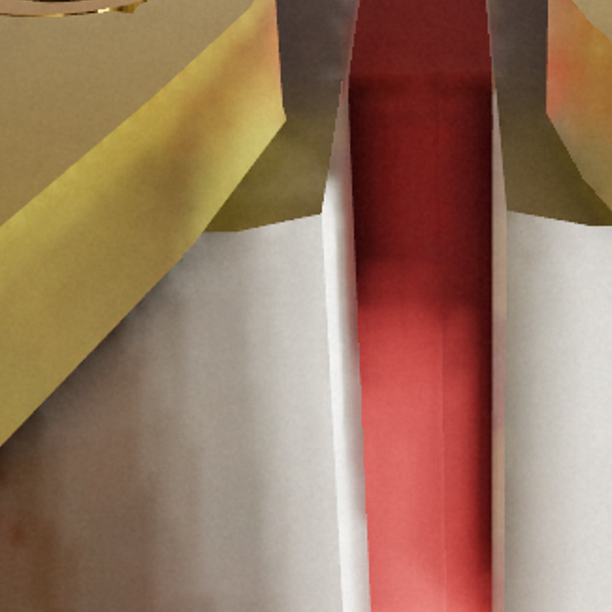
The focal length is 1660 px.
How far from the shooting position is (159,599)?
1.79 inches

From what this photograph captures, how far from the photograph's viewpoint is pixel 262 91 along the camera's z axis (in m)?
0.043

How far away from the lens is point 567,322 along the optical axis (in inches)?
1.62

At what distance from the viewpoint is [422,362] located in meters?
0.057

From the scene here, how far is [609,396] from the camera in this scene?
0.137 feet

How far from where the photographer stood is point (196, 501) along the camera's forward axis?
4.4 centimetres

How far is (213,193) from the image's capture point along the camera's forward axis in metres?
0.040

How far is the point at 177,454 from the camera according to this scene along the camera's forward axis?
4.3 centimetres

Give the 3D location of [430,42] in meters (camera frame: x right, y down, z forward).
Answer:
(0.004, -0.009, 0.056)

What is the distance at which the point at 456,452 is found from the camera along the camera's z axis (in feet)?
0.191

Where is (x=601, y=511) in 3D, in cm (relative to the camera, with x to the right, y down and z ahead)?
(0.8, 0.5, 4.3)

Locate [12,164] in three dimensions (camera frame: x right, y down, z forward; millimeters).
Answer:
(-6, -3, 32)
